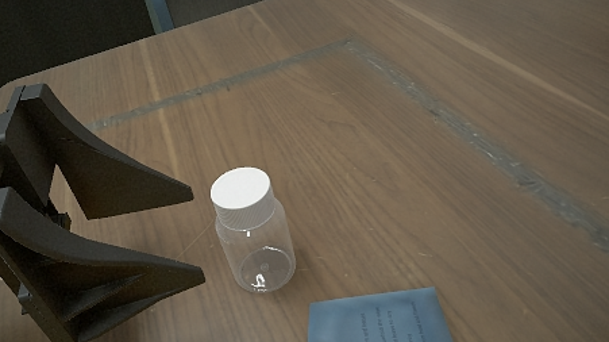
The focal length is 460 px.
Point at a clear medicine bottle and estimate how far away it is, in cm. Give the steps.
Position in the image: (270, 261)
Edges: (227, 259), (290, 239)
Span in pixels = sqrt((290 - 227)^2 + (259 - 239)^2) = 66 px
Real span: about 4.3 cm
Distance = focal length * real span / span in pixels = 460 * 4.3 / 66 = 30.0 cm
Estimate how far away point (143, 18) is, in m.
1.770
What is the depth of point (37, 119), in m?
0.272
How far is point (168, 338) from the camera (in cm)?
30.1
